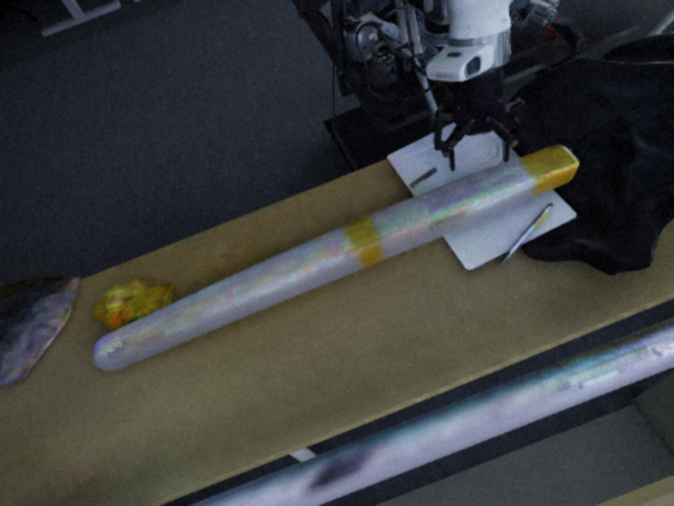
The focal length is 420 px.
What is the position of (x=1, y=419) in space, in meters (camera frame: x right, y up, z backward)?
(-0.570, -0.283, -0.707)

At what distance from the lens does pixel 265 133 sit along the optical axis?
2088 millimetres

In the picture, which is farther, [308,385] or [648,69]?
[648,69]

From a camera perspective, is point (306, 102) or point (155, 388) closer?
point (155, 388)

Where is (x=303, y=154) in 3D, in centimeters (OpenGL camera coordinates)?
(-15.7, 45.9, -194.6)

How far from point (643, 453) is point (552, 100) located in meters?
0.920

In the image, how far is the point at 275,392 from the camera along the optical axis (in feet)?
2.087

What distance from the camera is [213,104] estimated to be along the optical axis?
91.29 inches

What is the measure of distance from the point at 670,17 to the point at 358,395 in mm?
2057

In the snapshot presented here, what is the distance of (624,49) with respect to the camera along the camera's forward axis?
870mm

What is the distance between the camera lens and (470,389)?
48.78 inches

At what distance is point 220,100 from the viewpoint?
2.327 meters

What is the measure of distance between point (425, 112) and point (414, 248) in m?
0.308

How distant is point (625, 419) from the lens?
1.108 m

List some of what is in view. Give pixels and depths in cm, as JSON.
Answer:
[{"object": "long wrapped package", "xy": [204, 311], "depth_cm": 66.7}, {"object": "white board", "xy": [490, 244], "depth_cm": 68.2}, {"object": "pen", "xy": [512, 249], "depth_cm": 65.9}]

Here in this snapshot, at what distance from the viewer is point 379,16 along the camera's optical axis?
41.07 inches

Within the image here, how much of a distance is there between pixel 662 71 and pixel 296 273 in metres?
0.792

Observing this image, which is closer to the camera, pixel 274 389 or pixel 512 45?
pixel 274 389
